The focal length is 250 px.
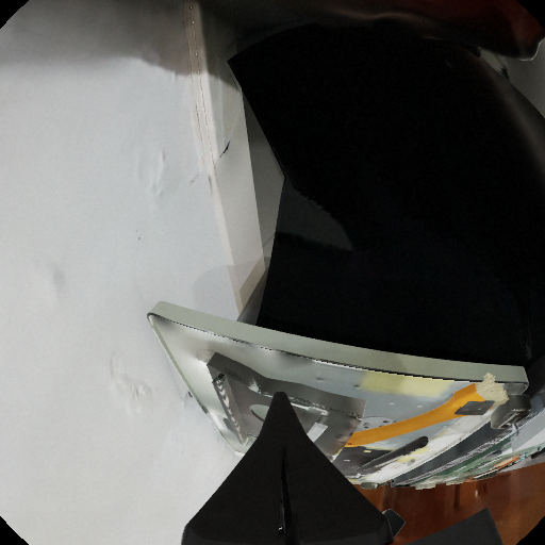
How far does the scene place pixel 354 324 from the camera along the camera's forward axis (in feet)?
0.41

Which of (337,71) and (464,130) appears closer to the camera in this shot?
(464,130)

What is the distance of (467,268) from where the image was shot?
0.11 metres

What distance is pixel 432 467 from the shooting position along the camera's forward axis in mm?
164

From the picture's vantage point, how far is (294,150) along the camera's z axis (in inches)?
6.23

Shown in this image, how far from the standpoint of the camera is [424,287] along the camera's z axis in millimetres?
121

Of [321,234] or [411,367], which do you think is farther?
[321,234]

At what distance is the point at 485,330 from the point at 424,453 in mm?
153

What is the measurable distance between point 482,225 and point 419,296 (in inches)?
2.49

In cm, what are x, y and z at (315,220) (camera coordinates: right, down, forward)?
(2.5, -3.0, 14.5)

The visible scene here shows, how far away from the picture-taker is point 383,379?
0.11 metres

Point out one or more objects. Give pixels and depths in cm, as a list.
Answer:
- black precision screwdriver (414, 445): 14.0 cm
- orange brush (417, 423): 11.9 cm

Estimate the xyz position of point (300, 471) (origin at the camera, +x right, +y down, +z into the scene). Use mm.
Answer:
(7, 52, 51)

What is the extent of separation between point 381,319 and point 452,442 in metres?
0.15

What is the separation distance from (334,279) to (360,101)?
143 millimetres

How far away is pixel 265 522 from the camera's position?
1.34 inches

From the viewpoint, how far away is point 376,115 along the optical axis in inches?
6.00

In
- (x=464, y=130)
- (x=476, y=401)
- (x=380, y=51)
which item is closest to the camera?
(x=476, y=401)
